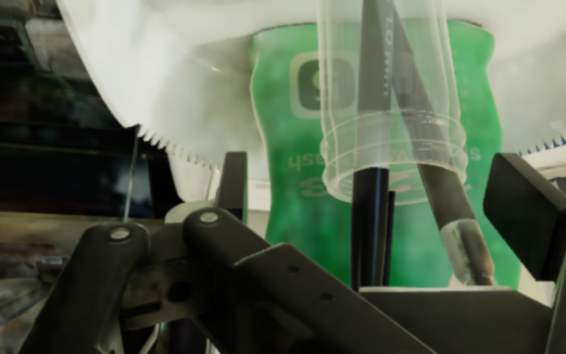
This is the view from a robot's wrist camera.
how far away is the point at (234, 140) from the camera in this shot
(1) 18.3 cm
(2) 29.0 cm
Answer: 2
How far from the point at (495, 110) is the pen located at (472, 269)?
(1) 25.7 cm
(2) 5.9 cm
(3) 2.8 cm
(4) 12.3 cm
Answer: 4
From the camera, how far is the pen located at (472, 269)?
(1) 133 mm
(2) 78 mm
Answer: 1
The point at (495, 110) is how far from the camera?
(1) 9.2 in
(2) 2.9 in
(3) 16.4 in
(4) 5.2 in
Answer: 1
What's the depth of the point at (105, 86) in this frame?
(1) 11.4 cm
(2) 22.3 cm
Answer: 2
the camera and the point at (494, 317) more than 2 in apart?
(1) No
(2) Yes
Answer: 2
